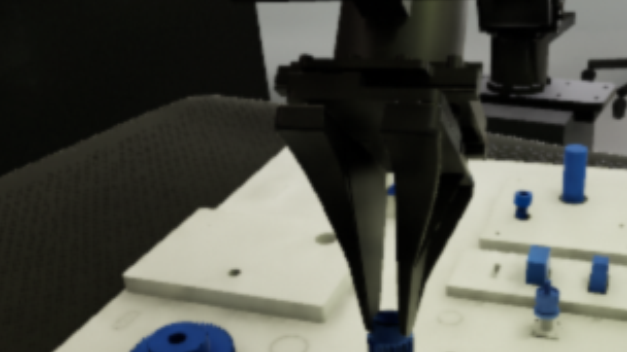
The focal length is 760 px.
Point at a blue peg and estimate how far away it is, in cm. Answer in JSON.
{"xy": [578, 169], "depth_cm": 56.2}
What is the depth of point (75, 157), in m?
0.783
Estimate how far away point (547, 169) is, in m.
0.652
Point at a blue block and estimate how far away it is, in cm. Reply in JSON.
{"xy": [539, 270], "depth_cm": 47.3}
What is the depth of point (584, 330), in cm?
44.7
